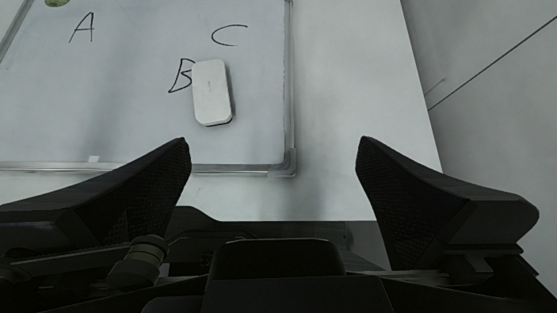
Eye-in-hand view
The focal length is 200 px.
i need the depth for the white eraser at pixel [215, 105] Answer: approx. 343 mm
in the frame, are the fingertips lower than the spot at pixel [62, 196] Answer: no
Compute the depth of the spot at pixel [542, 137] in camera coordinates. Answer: approx. 246 mm
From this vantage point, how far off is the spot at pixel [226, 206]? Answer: approx. 334 mm
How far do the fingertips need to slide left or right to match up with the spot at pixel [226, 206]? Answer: left by 87 mm
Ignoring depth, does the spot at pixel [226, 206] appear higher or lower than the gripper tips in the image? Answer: lower
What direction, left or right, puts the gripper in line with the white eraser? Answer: left
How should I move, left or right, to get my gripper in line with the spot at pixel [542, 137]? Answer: right
